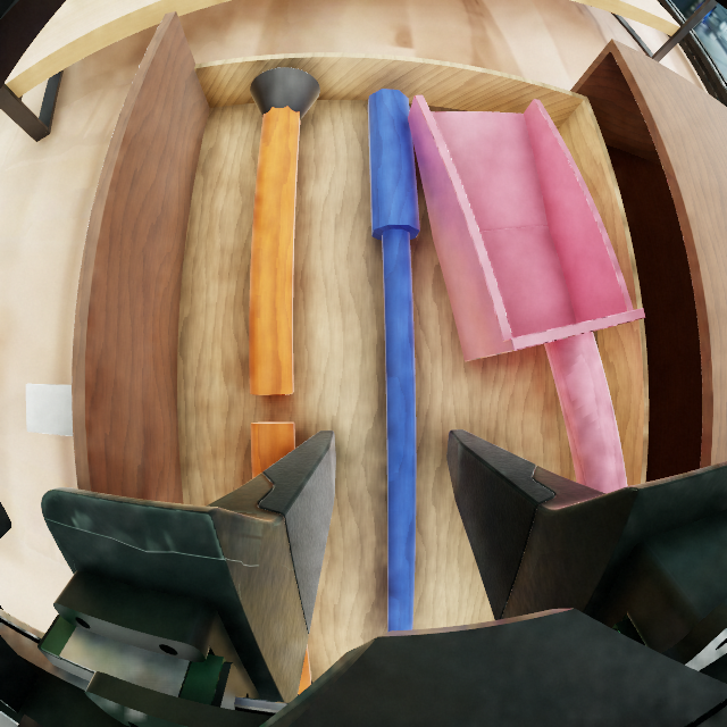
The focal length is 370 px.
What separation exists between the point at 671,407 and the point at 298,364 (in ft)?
0.520

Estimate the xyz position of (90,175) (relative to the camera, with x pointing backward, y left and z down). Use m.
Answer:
(-0.116, 0.117, -0.081)

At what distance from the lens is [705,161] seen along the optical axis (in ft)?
0.239

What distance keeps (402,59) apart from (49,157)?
0.165 m

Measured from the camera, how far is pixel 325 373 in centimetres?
11.1

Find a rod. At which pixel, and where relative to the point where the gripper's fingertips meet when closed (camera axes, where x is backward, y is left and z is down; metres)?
(393, 235), offset (0.004, 0.000, -0.063)

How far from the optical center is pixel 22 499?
0.104m

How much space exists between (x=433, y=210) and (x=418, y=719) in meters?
0.119

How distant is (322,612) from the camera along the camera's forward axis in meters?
0.106

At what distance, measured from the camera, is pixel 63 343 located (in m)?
0.111

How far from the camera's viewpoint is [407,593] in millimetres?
100

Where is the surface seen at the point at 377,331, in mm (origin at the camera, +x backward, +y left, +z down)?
(-114, -4, -10)

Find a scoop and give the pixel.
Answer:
[510,277]

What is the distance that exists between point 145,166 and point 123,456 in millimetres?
73

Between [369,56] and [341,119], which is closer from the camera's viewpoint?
[369,56]

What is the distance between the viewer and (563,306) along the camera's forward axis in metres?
0.117

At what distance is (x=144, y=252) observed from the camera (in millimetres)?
83

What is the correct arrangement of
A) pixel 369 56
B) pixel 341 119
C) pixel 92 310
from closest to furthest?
pixel 92 310 → pixel 369 56 → pixel 341 119

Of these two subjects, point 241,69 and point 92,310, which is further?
point 241,69
